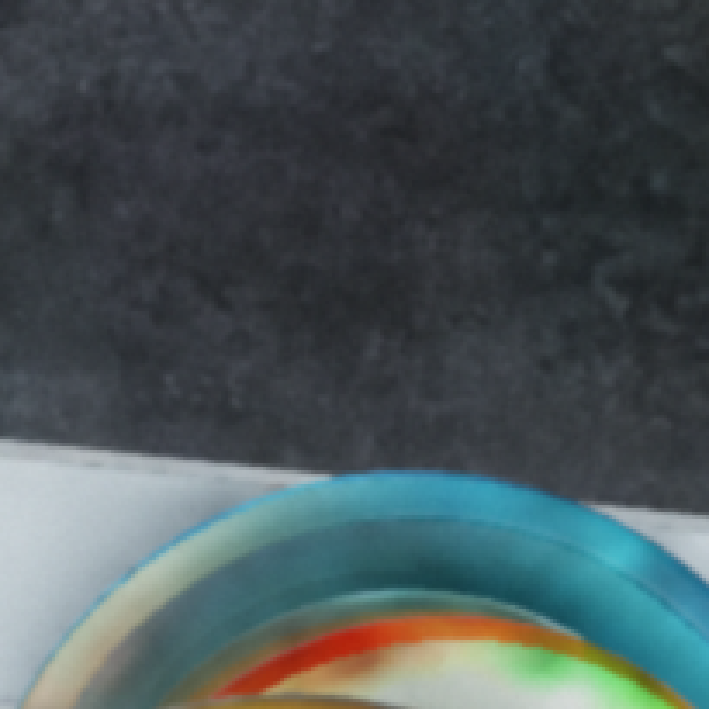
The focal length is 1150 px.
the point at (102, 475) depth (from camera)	13.2 cm
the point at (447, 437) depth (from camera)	94.5 cm
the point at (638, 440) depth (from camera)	96.7 cm
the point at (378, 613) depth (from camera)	11.4 cm
